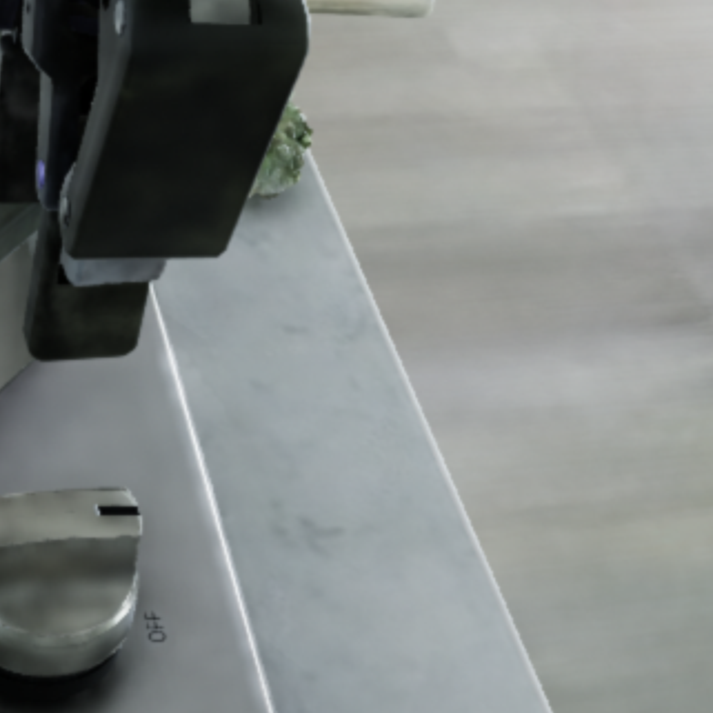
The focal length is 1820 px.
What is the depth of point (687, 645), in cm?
167.7
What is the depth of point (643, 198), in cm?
226.2
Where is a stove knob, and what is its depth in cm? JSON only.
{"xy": [14, 563], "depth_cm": 40.1}
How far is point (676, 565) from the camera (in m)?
1.758
